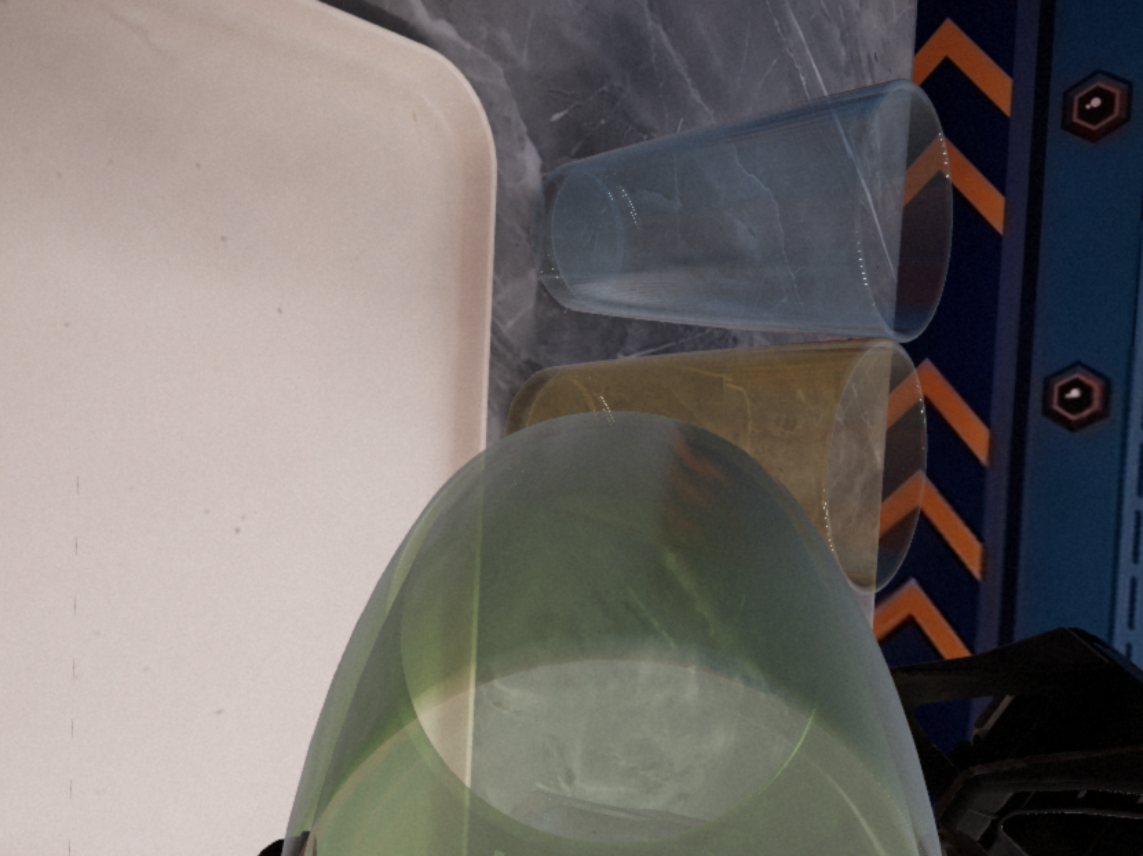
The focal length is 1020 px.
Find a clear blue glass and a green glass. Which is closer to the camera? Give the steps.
Clear blue glass: at (804, 242), depth ≈ 31.4 cm
Green glass: at (548, 714), depth ≈ 7.5 cm
Depths: 7.5 < 31.4
Closer: green glass
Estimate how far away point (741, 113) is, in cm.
51.3
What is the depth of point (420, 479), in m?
0.353
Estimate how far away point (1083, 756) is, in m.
0.248
